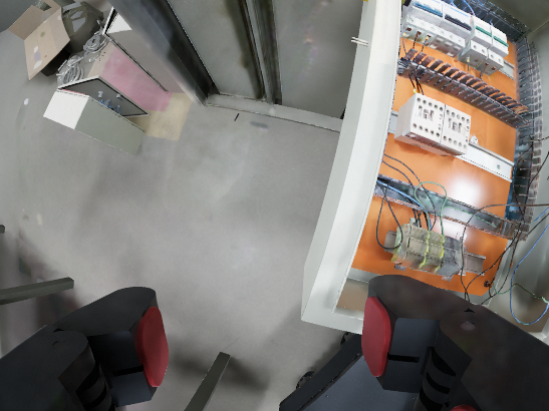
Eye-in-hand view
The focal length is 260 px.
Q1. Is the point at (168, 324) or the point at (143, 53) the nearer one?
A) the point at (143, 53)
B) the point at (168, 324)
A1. A)

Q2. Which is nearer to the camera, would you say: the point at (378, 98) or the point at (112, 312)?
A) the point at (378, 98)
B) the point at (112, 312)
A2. B)

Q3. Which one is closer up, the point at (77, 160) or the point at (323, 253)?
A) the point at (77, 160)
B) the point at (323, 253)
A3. B)

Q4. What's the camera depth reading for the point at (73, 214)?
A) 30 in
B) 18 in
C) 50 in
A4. C)

